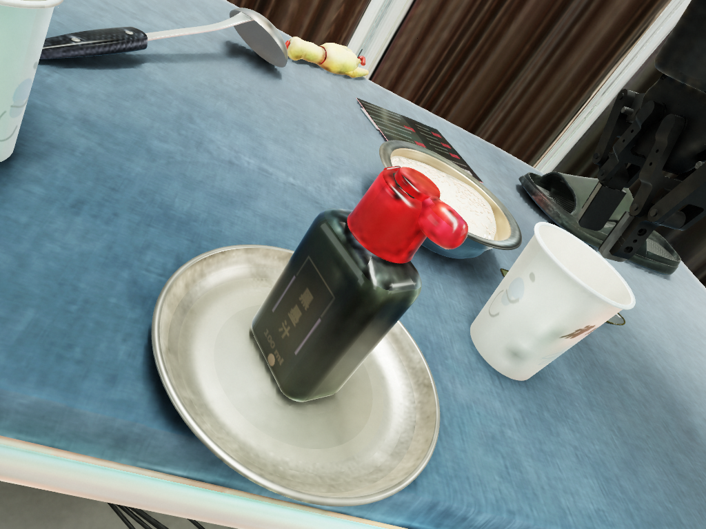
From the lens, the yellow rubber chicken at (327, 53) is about 60 cm away.
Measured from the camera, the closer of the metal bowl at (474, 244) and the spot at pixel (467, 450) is the spot at pixel (467, 450).
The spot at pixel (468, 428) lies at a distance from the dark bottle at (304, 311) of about 12 cm.
